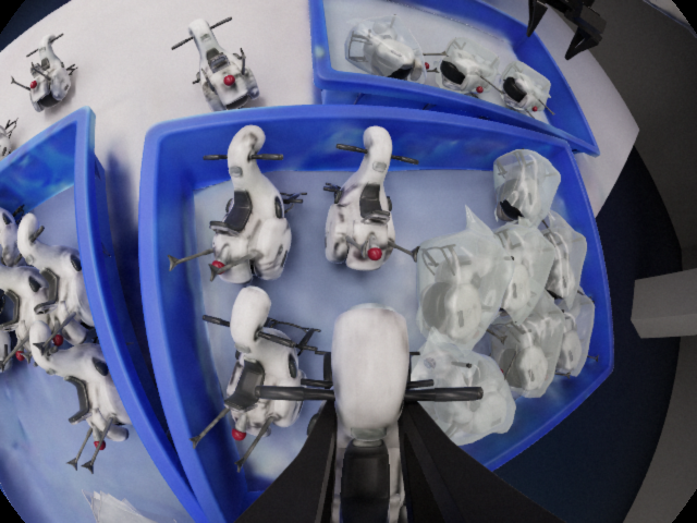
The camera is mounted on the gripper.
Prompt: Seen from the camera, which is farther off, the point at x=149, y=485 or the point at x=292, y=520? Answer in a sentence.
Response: Looking at the point at x=149, y=485 and the point at x=292, y=520, the one further back is the point at x=149, y=485.

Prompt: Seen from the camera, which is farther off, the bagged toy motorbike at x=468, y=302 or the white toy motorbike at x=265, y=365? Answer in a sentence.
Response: Looking at the bagged toy motorbike at x=468, y=302 and the white toy motorbike at x=265, y=365, the one further back is the bagged toy motorbike.

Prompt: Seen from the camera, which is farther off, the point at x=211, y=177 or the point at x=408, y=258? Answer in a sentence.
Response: Looking at the point at x=211, y=177 and the point at x=408, y=258, the one further back is the point at x=408, y=258.

